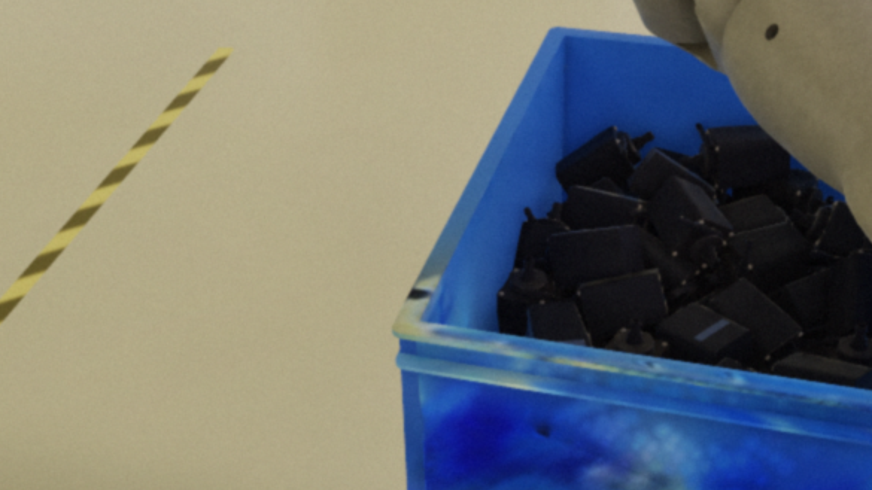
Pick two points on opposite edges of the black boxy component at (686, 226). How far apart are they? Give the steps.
Real size ≈ 5.4 cm
Edges: (664, 245), (714, 205)
Apparent size = √((714 − 664)² + (245 − 205)²) = 64 px
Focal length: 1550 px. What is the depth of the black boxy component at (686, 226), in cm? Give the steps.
Distance = focal length × real size ÷ apparent size = 1550 × 5.4 ÷ 64 = 130.8 cm
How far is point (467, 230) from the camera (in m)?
1.11
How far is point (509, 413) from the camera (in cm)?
104.1
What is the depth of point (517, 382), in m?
1.01
